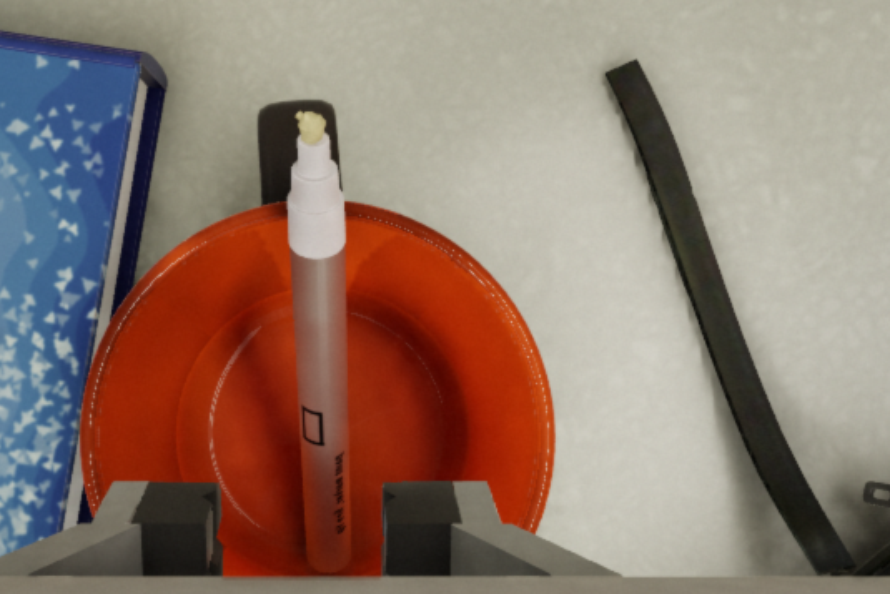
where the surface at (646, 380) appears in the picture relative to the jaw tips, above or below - above
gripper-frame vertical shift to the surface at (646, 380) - 1.9 centimeters down
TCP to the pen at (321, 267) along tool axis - 5.5 centimeters
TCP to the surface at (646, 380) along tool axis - 13.4 centimeters
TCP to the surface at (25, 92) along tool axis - 13.4 centimeters
